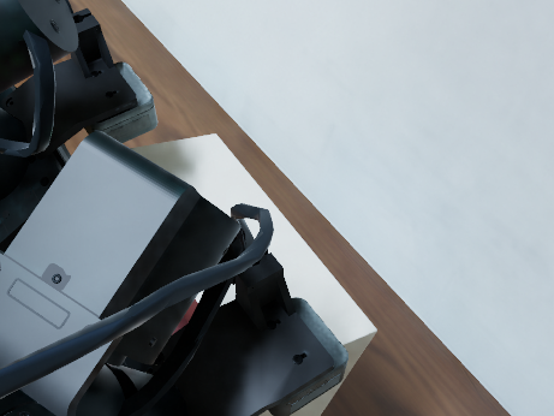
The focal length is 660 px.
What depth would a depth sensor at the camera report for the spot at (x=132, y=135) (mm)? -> The spot at (x=132, y=135) is at a depth of 397 millimetres.
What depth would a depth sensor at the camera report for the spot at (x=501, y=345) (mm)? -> The spot at (x=501, y=345) is at a depth of 610 millimetres.
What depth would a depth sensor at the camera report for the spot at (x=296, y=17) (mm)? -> The spot at (x=296, y=17) is at a depth of 709 millimetres.
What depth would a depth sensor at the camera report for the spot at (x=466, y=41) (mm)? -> The spot at (x=466, y=41) is at a depth of 566 millimetres.
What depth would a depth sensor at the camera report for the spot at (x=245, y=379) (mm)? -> The spot at (x=245, y=379) is at a depth of 282 millimetres.
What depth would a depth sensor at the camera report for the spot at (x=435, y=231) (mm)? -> The spot at (x=435, y=231) is at a depth of 637 millimetres.
